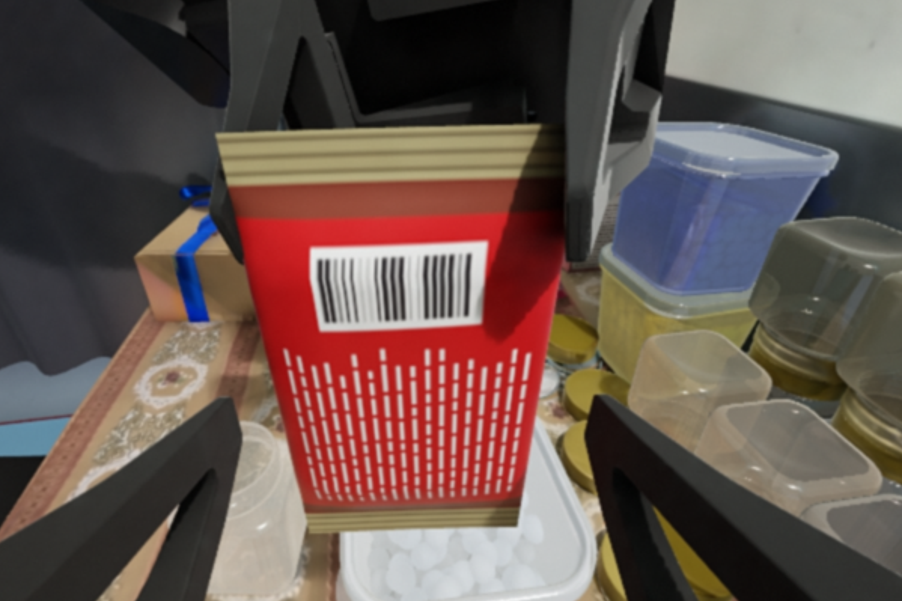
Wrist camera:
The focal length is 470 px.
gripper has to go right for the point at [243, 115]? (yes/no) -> No
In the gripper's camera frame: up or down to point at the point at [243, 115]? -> Up
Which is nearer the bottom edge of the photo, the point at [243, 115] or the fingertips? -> The fingertips
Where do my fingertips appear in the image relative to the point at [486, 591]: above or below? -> Above
